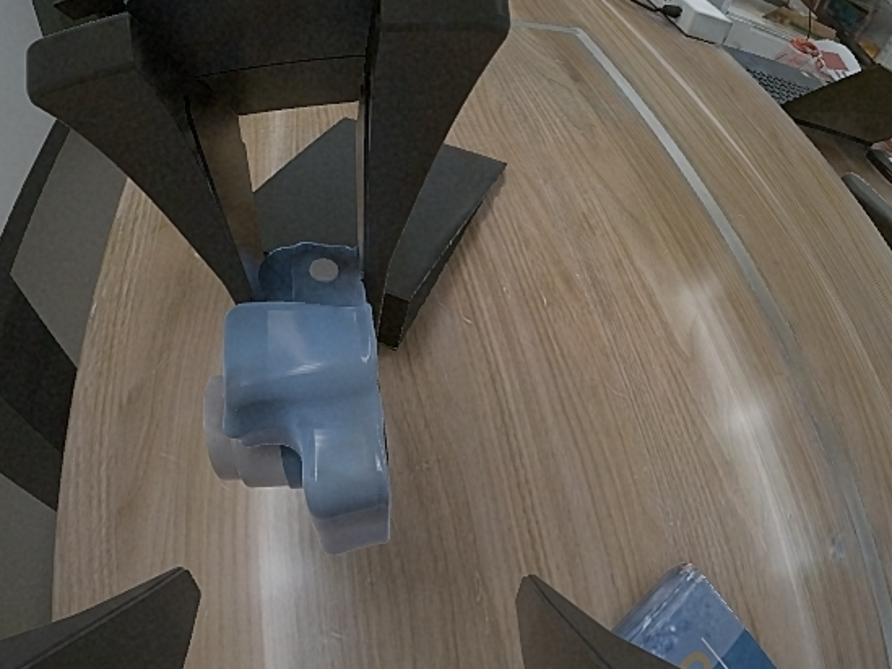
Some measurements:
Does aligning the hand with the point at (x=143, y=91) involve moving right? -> no
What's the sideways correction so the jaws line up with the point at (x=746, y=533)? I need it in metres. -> 0.202 right
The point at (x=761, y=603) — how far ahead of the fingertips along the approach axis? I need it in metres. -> 0.053
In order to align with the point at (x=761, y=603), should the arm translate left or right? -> right
